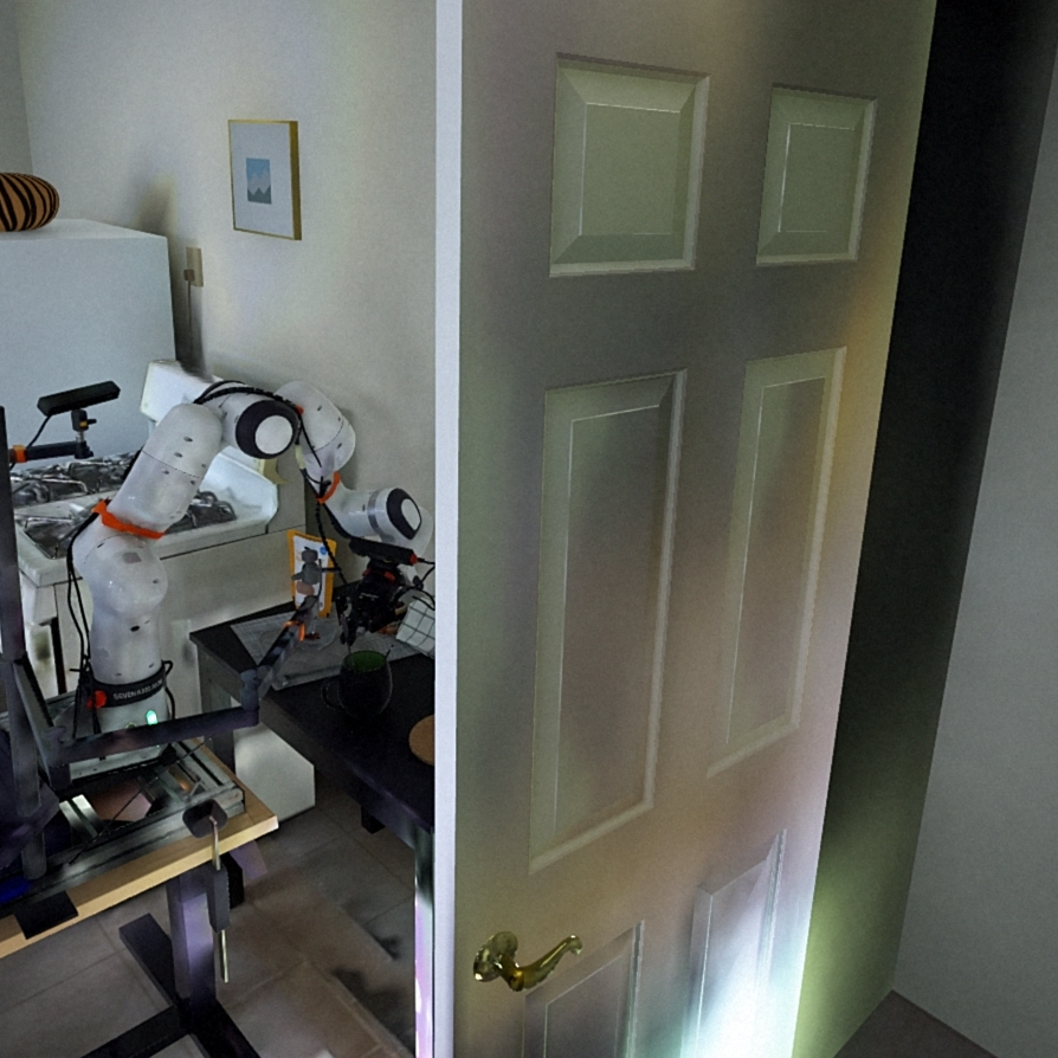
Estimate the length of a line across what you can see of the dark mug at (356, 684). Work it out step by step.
Actual size ≈ 13.2 cm
Edge pixels: (322, 684), (391, 684)
Apparent size = 391 - 322 = 69 px
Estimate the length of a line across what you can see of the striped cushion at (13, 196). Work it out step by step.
Actual size ≈ 16.4 cm
Edge pixels: (13, 172), (13, 231)
Apparent size = 231 - 172 = 59 px
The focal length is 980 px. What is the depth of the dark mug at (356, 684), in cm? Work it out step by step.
Distance = focal length * actual size / apparent size = 980 * 13.2 / 69 = 187.5 cm
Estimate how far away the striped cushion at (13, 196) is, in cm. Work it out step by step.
Distance = focal length * actual size / apparent size = 980 * 16.4 / 59 = 272.4 cm
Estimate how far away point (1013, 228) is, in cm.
172.7
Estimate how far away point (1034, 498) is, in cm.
183.8
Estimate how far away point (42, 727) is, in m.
1.20
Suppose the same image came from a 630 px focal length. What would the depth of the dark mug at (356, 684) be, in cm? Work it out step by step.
Distance = focal length * actual size / apparent size = 630 * 13.2 / 69 = 120.5 cm
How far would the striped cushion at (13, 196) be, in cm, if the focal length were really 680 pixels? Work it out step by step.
Distance = focal length * actual size / apparent size = 680 * 16.4 / 59 = 189.0 cm
